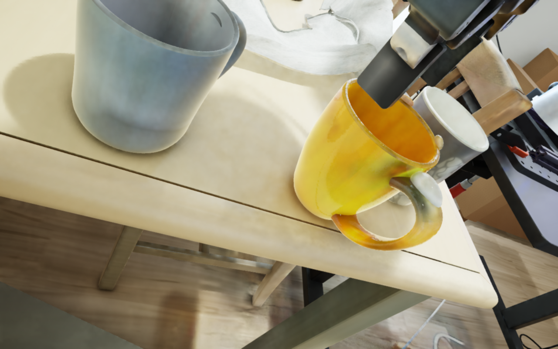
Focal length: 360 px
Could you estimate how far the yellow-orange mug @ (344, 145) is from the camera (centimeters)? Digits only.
23.3
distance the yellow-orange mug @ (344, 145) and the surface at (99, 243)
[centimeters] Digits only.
92.4
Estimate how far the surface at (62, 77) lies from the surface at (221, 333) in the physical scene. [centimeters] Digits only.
89.3
